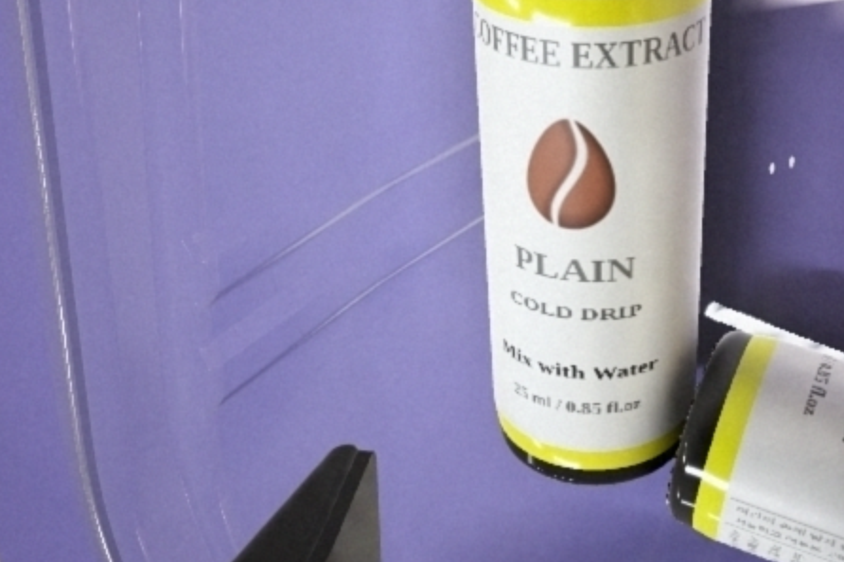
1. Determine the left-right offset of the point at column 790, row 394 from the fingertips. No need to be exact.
2 centimetres right
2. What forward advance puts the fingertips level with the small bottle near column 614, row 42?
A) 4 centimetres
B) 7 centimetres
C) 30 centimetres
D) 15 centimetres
A) 4 centimetres
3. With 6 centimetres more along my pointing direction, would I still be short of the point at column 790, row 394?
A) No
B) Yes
A) No
